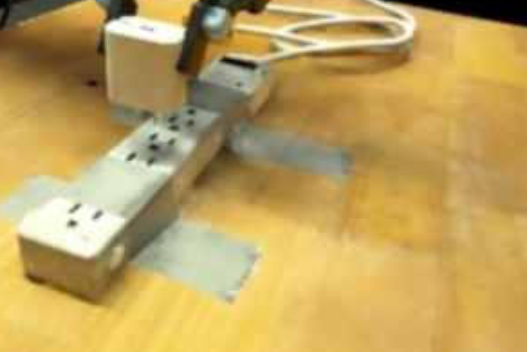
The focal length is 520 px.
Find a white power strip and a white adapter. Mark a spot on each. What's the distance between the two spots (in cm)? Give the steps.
White power strip: pixel (47, 231), depth: about 24.2 cm
White adapter: pixel (152, 80), depth: about 27.8 cm
Difference across the image: about 8.8 cm
Depth difference = 27.8 - 24.2 = 3.6 cm
Straight-line distance = sqrt(difference across the image^2 + depth difference^2) = sqrt(8.8^2 + 3.6^2) = 9.5 cm
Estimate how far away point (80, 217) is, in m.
0.254
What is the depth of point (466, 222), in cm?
33.3
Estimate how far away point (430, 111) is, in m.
0.478
